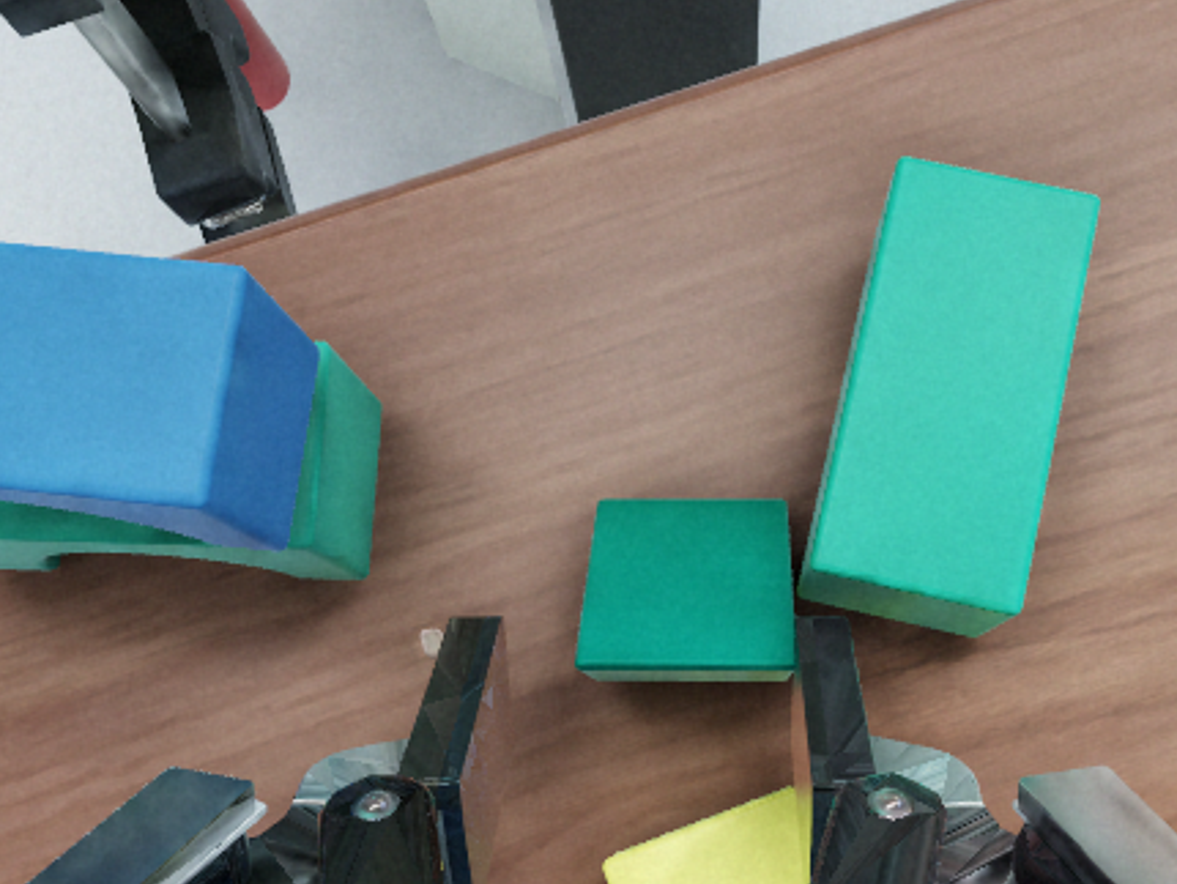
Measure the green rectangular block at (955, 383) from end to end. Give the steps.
True size ≈ 6.3 cm
Opposite edges: (904, 621), (1001, 175)
Size in pixels = sqrt((1001 - 904)^2 + (621 - 175)^2) = 456 px
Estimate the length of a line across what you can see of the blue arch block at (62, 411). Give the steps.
True size ≈ 3.0 cm
Opposite edges: (52, 508), (79, 249)
Size in pixels = sqrt((79 - 52)^2 + (508 - 249)^2) = 260 px
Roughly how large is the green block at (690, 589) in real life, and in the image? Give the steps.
True size ≈ 2.9 cm
Opposite edges: (585, 589), (793, 589)
Size in pixels = 793 - 585 = 208 px
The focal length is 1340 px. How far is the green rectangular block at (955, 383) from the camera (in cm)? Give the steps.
Depth = focal length * true size / size in pixels = 1340 * 6.3 / 456 = 18.5 cm
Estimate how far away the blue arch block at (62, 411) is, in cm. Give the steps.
Depth = focal length * true size / size in pixels = 1340 * 3.0 / 260 = 15.5 cm
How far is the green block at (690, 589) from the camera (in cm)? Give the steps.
Depth = focal length * true size / size in pixels = 1340 * 2.9 / 208 = 18.7 cm
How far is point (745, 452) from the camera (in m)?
0.209
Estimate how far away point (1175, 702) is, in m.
0.201
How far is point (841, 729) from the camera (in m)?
0.156
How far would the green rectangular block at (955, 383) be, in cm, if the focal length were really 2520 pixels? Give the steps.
Depth = focal length * true size / size in pixels = 2520 * 6.3 / 456 = 34.8 cm
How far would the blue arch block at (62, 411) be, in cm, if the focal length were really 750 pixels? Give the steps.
Depth = focal length * true size / size in pixels = 750 * 3.0 / 260 = 8.7 cm
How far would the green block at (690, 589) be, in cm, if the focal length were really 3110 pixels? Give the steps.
Depth = focal length * true size / size in pixels = 3110 * 2.9 / 208 = 43.4 cm
